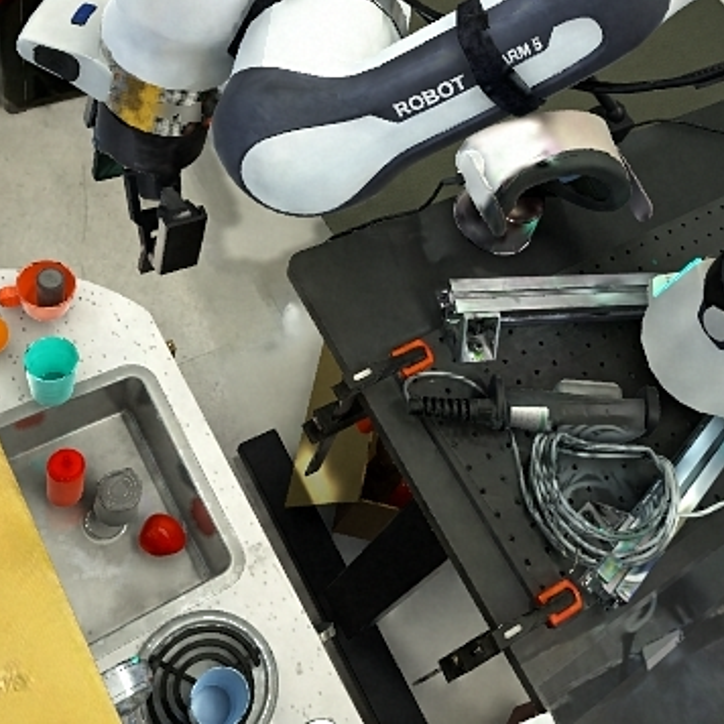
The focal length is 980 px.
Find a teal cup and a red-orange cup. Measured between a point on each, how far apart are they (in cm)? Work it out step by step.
Teal cup: at (41, 365), depth ≈ 97.0 cm
Red-orange cup: at (11, 293), depth ≈ 98.2 cm
Offset in the image plane ≈ 7.9 cm
Depth offset = 98.2 - 97.0 = 1.2 cm
Total distance = sqrt(offset in the image plane^2 + depth offset^2) = sqrt(7.9^2 + 1.2^2) = 8.0 cm
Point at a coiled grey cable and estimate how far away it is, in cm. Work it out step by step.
Pixel: (537, 448)
Edges: (526, 490), (679, 516)
Size in the image = sqrt((679 - 526)^2 + (516 - 490)^2) = 155 px
True size ≈ 14.6 cm
Depth = focal length * true size / size in the image = 980 * 14.6 / 155 = 92.3 cm
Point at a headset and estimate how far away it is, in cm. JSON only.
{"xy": [515, 165], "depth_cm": 95.9}
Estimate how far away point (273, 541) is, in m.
1.53
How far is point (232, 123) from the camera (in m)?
0.51
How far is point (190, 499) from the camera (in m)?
0.99
